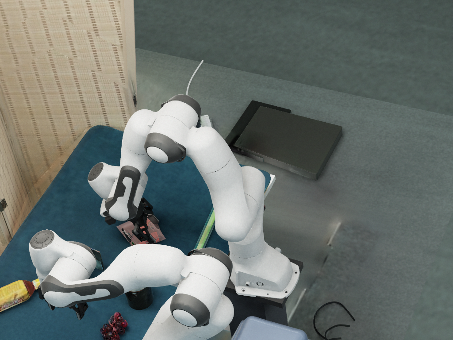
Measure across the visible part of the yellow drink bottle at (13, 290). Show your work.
Real size ≈ 6.9 cm
Edges: (10, 283), (19, 303)
Size in the image = √((19 - 10)² + (303 - 283)²) = 22 px
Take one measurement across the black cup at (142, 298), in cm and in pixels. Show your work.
Real size ≈ 8.3 cm
Edges: (127, 302), (153, 296)
Size in the image = √((153 - 127)² + (302 - 296)²) = 27 px
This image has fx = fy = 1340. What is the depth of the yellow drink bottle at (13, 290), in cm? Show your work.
Depth = focal length · real size / size in the image = 1340 · 6.9 / 22 = 420.3 cm
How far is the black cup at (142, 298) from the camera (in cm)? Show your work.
Depth = focal length · real size / size in the image = 1340 · 8.3 / 27 = 411.9 cm
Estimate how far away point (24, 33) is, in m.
4.487
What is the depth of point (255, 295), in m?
4.134
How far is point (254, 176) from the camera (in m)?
3.960
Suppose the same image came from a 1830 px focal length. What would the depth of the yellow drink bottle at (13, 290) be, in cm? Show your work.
Depth = focal length · real size / size in the image = 1830 · 6.9 / 22 = 574.0 cm
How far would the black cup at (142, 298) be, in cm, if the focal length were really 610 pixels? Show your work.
Depth = focal length · real size / size in the image = 610 · 8.3 / 27 = 187.5 cm
